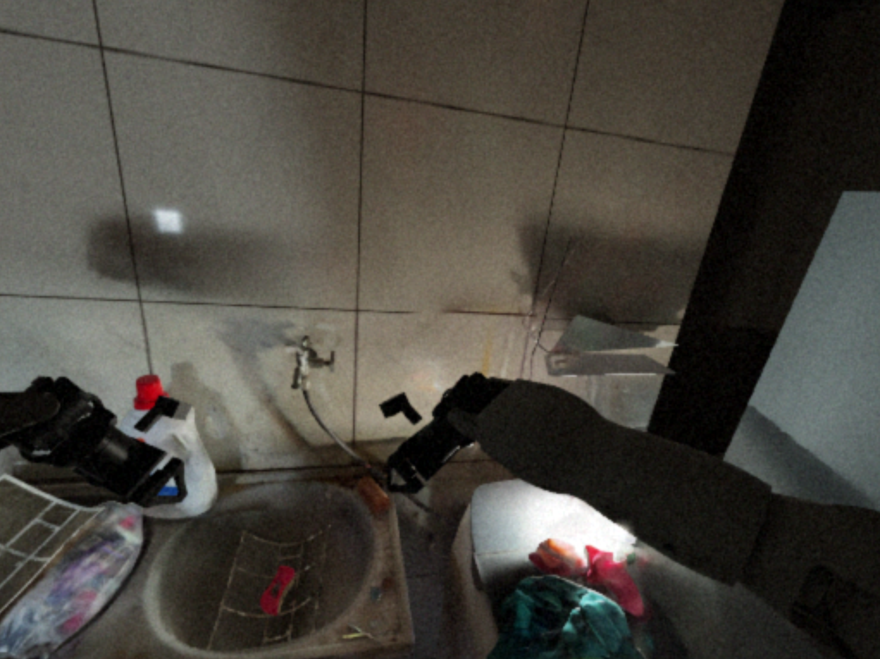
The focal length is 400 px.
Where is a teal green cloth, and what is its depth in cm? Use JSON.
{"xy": [555, 639], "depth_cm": 67.4}
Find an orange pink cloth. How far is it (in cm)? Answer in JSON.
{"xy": [546, 556], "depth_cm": 83.0}
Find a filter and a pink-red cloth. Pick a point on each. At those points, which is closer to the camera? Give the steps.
Filter: at (307, 563), depth ≈ 100.1 cm
Pink-red cloth: at (612, 577), depth ≈ 79.8 cm
Comparison: 79.8 < 100.1
Answer: pink-red cloth
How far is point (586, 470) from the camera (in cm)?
40.6
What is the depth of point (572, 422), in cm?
43.8
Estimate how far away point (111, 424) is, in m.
0.49
